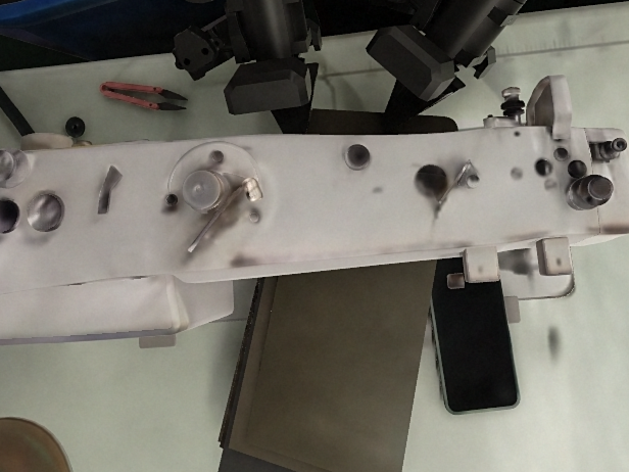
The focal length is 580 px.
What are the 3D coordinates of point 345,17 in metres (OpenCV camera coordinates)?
(0.049, -0.346, 0.893)

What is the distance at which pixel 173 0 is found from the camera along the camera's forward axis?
2.590 ft

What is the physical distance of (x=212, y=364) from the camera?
0.63 meters

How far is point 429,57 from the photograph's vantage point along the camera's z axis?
0.40 m

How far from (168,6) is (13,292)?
518mm

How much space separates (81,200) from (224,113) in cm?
25.9

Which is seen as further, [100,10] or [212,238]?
[100,10]

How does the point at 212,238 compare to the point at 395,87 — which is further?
the point at 395,87

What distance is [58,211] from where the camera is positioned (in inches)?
16.52

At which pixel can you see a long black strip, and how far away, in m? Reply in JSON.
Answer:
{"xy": [25, 128], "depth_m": 0.673}

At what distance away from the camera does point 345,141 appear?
0.40 metres

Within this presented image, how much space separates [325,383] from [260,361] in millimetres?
63

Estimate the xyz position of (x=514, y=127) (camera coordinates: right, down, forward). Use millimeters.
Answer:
(136, -74, 383)

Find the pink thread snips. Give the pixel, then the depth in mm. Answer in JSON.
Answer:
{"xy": [146, 103], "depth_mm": 650}

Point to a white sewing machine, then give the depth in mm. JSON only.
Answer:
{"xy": [152, 241], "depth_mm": 412}

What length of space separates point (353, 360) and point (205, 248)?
19.0 centimetres

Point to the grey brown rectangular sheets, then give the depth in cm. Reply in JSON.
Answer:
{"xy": [306, 410], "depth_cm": 53.0}

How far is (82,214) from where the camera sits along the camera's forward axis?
0.42 metres

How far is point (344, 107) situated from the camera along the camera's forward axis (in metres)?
0.63

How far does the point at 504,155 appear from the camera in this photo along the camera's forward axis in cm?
38.0

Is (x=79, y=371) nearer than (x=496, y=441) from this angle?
No
